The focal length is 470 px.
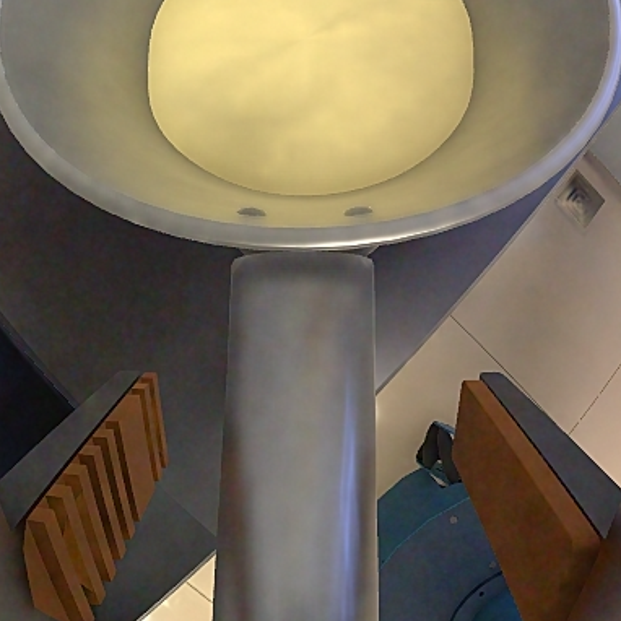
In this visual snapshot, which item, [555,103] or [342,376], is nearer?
[342,376]

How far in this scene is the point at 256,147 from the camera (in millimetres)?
150

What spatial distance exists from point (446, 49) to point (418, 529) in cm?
65.4

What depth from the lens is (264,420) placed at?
69 millimetres

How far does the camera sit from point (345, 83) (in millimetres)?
151

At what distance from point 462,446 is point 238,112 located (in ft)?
0.433

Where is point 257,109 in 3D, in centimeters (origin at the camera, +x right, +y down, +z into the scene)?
(-1.8, -6.9, 15.3)

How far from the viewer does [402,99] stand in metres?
0.150

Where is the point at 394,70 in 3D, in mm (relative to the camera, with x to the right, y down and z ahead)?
(30, -84, 151)

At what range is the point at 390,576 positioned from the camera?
2.089 ft

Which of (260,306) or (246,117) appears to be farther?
(246,117)

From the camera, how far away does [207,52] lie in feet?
0.509

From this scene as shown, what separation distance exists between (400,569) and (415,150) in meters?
0.669

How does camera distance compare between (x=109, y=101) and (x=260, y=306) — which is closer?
(x=260, y=306)

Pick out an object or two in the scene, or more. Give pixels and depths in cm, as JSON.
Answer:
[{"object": "silver pan", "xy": [234, 15], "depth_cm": 15.4}]

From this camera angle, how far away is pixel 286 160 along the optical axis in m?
0.150

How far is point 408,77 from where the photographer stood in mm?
150

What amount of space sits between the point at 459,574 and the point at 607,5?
2.459 ft
